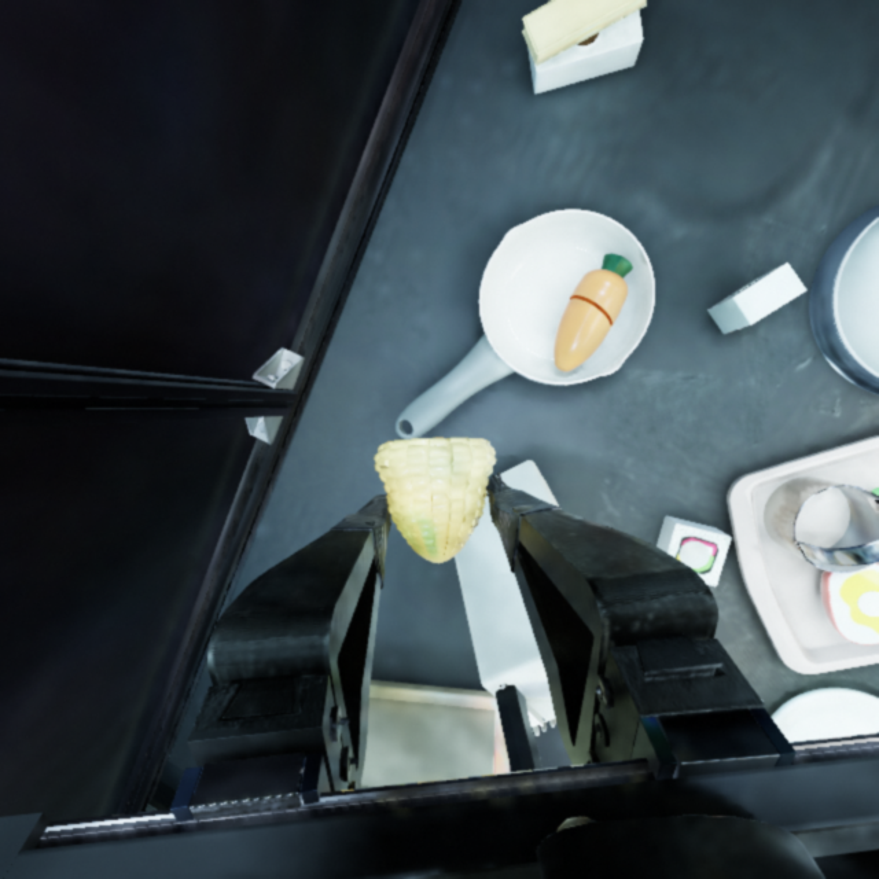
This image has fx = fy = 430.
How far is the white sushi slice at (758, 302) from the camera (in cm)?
28.7
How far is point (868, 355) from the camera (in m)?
0.27
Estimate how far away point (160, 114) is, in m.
0.18
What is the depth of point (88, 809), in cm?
36.5
